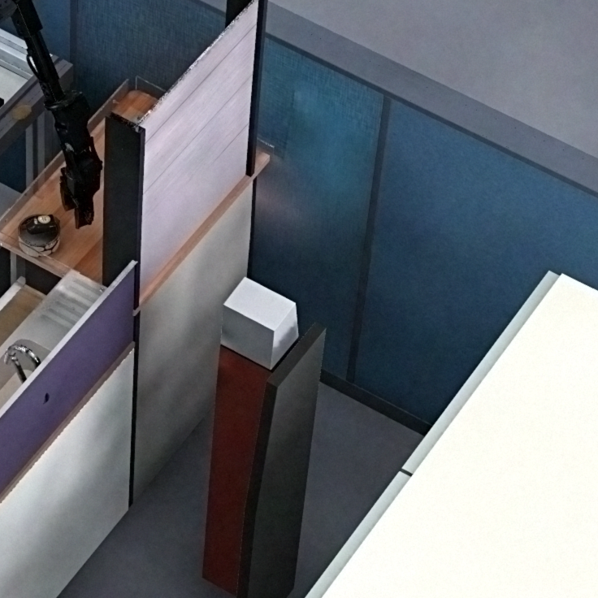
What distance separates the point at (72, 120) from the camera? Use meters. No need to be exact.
4.2 m
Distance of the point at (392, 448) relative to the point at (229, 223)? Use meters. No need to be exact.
0.6 m
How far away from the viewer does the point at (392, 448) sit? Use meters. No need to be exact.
4.8 m
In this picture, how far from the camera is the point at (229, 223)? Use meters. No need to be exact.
4.5 m
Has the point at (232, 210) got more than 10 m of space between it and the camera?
no
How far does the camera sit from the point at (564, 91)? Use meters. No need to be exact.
5.4 m
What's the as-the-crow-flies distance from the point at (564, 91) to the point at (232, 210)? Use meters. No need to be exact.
1.1 m
